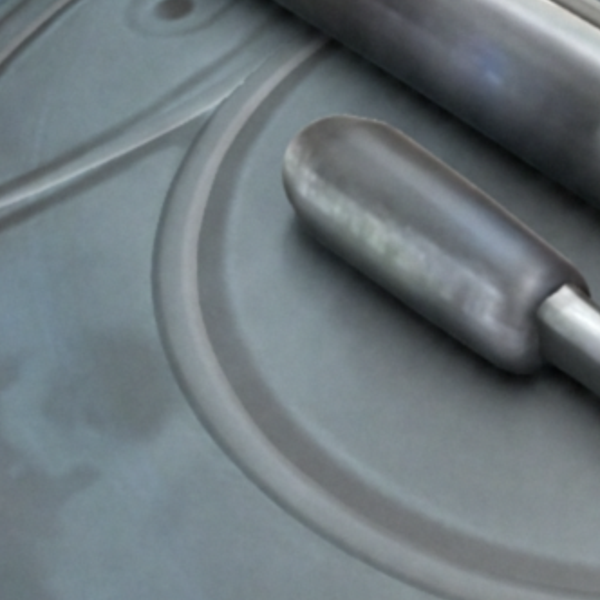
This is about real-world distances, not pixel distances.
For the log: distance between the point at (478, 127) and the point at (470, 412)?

Around 0.061 m, point to point.

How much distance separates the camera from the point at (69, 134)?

It's 0.366 m away.

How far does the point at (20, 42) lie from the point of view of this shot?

The point at (20, 42) sits about 0.391 m away.

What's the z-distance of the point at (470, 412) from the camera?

The point at (470, 412) sits about 0.300 m away.

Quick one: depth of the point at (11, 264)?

About 0.341 m.

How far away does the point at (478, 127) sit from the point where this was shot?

I'd say 0.338 m.

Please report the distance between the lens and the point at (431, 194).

Its depth is about 0.306 m.

